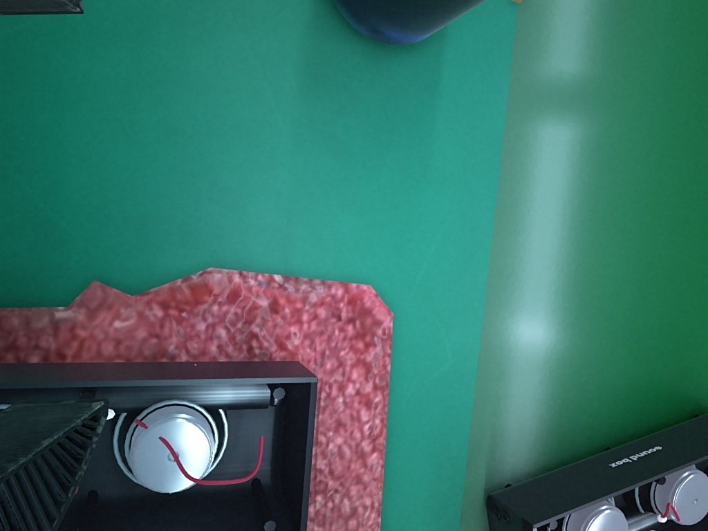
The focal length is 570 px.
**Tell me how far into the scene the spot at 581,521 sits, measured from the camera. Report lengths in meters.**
I'd say 0.402 m.

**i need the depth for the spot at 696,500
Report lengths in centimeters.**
The camera is 42.8 cm from the spot at 696,500.

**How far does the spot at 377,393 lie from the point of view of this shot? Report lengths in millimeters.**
I'd estimate 376 mm.

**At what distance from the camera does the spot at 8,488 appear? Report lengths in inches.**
4.8 in from the camera.

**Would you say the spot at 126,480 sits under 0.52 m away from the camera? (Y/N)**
Y

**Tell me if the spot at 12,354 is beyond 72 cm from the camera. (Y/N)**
N

